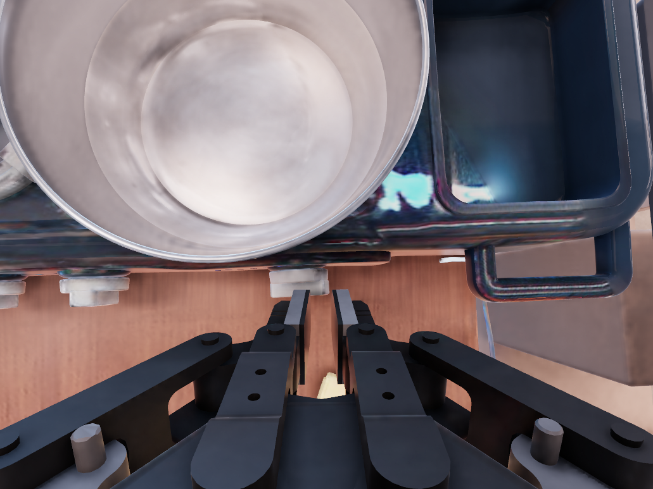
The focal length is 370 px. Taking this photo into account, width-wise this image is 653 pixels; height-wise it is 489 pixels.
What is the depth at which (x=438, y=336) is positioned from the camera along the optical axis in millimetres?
106

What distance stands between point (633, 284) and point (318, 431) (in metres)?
0.468

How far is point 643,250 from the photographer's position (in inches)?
15.90

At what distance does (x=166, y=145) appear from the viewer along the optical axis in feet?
0.486

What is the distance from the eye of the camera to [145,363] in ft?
0.310

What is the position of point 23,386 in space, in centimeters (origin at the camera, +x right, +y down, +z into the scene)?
(-15.0, 7.1, 18.4)

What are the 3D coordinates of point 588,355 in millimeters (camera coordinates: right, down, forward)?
(321, 137, 448)

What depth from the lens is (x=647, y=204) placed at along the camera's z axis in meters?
0.705

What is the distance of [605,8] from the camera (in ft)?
0.532

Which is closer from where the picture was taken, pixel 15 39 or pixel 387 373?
pixel 387 373

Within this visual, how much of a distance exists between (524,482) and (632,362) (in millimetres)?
449

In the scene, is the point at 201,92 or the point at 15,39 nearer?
the point at 15,39

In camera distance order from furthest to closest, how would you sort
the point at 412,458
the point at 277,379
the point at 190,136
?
the point at 190,136 → the point at 277,379 → the point at 412,458

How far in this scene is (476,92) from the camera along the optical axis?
0.191 metres

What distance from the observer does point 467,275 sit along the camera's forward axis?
16.3 cm

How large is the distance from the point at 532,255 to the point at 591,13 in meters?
0.456

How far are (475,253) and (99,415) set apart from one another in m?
0.139

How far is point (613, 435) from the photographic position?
0.068 metres

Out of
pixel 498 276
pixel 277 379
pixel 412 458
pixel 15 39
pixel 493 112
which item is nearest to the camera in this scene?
pixel 412 458

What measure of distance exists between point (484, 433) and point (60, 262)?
166 mm

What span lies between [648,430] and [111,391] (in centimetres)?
98.3

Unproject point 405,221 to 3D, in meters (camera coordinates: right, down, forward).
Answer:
(0.032, -0.009, 0.151)

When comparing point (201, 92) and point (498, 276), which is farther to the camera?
point (498, 276)
